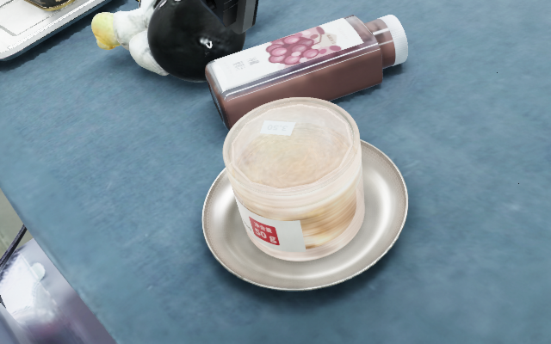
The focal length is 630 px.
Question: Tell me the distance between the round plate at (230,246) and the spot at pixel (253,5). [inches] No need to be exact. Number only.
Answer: 9

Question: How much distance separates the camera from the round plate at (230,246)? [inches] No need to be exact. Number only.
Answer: 17

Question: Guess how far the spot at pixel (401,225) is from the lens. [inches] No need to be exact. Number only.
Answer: 16

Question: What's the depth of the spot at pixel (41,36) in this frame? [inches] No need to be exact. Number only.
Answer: 25

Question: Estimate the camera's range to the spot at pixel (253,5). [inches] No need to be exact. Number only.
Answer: 9

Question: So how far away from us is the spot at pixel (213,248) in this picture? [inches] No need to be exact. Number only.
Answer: 16

